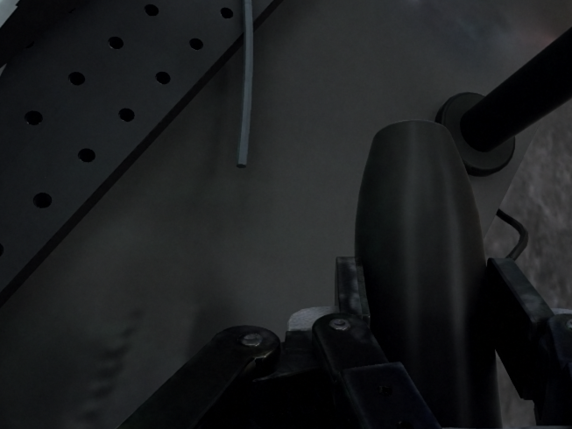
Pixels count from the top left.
Q: What's the distance between pixel (174,404) and pixel (204,3)?
Options: 49 centimeters | 23 centimeters
A: 23 centimeters
Q: From this vantage point, how far off is pixel (473,225)?
Options: 16 centimeters | 25 centimeters
A: 16 centimeters
Q: Distance of pixel (65,426) from the lens?
Options: 149 centimeters | 43 centimeters | 81 centimeters | 23 centimeters
A: 23 centimeters
Q: Out of pixel (453,260) and pixel (204,3), which one is the farther away?
Options: pixel (453,260) | pixel (204,3)
A: pixel (204,3)
Q: At what distance from the camera does pixel (265,66) appear?
Options: 31 centimeters | 56 centimeters
A: 31 centimeters
